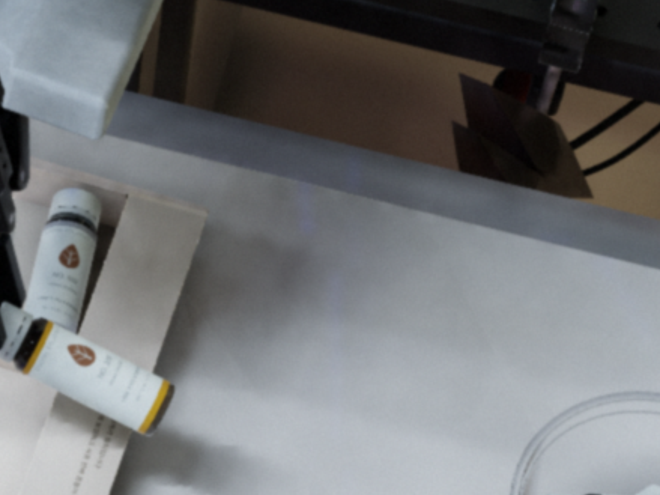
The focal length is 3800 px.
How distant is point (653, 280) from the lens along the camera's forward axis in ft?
5.595

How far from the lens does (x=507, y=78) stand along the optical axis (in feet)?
5.994

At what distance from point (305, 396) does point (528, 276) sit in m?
0.122

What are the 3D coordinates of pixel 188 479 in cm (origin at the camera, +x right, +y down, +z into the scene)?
(-6.0, 9.9, 162.2)

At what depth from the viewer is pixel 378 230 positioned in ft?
5.594

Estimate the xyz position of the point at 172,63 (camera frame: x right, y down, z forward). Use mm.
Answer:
(-97, -113, 2347)

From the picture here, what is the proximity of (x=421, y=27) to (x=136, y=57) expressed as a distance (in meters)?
0.390

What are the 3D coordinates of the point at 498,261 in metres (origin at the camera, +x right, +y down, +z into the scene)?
(0.075, 0.006, 1.703)

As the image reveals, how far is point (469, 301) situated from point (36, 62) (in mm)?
378

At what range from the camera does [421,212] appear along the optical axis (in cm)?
171.3

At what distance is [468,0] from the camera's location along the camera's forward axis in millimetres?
1747

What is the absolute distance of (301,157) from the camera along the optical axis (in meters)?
1.733

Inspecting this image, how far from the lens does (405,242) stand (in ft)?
5.587

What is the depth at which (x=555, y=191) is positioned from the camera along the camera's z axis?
6.151 ft

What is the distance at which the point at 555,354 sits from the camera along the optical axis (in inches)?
66.05
